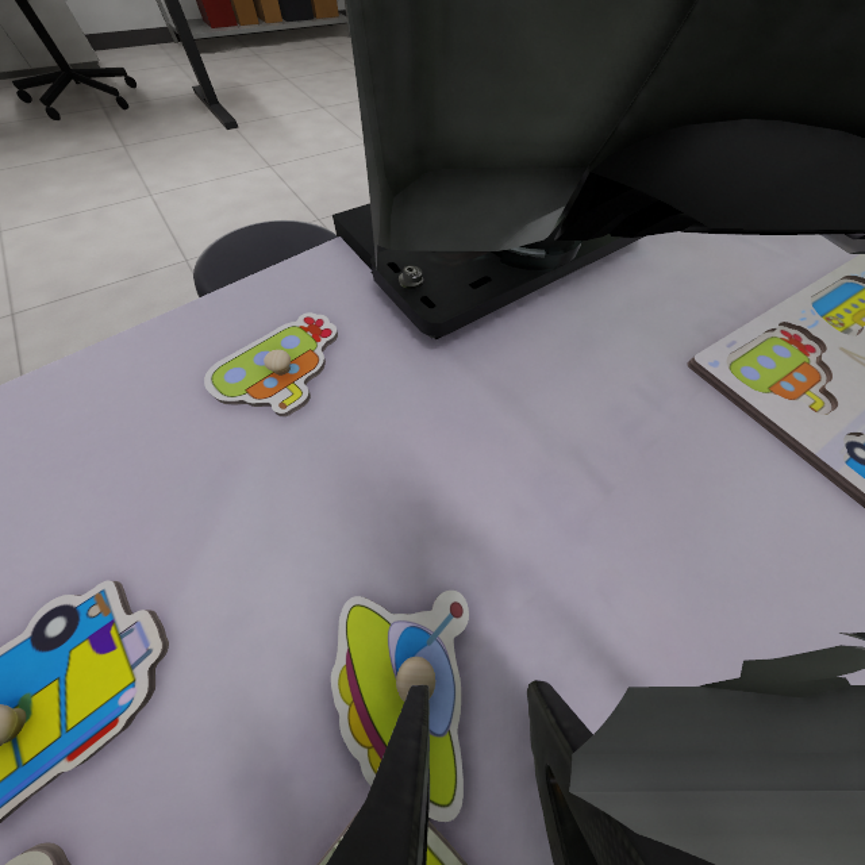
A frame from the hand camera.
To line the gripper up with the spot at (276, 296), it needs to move 11 cm to the left.
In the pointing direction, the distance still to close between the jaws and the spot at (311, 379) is 10 cm.
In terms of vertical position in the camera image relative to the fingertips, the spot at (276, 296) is further up.
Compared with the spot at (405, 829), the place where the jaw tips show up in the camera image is higher.
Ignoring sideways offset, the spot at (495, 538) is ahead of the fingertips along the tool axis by 6 cm.
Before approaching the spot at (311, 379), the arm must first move 8 cm to the left and 8 cm up.
